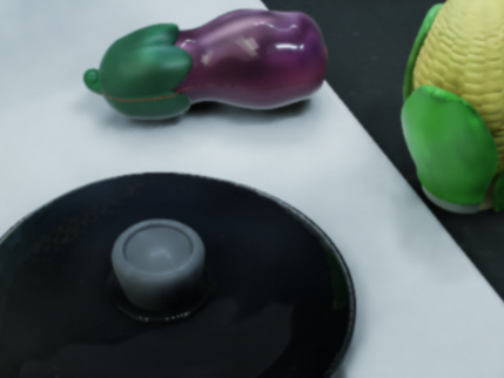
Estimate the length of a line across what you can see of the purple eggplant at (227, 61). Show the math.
Real span ≈ 8.2 cm
Opposite edges: (83, 75), (326, 52)
Apparent span = √((326 - 83)² + (75 - 52)²) = 244 px
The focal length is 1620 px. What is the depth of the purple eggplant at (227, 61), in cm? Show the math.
Distance = focal length · real span / apparent span = 1620 · 8.2 / 244 = 54.4 cm
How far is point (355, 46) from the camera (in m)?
0.598
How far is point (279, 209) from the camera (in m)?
0.508
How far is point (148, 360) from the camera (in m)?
0.459
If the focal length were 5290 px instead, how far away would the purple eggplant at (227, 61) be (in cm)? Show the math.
Distance = focal length · real span / apparent span = 5290 · 8.2 / 244 = 177.8 cm
